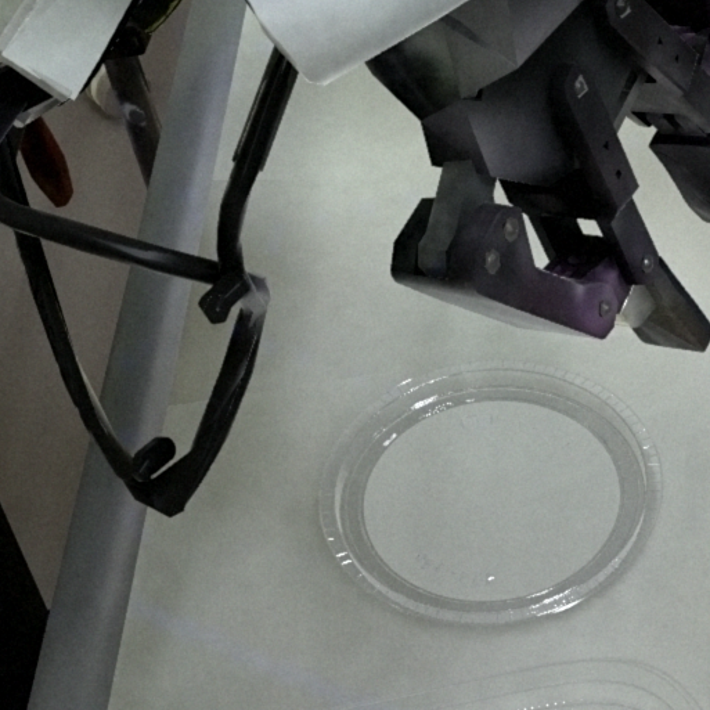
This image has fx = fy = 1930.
Prompt: What is the depth value of the spot at x=422, y=217?
Response: about 0.457 meters

Prompt: What is the depth value of the spot at x=648, y=552?
Response: about 0.677 meters

Prompt: What is the depth value of the clear lid at x=518, y=440?
Response: about 0.719 meters

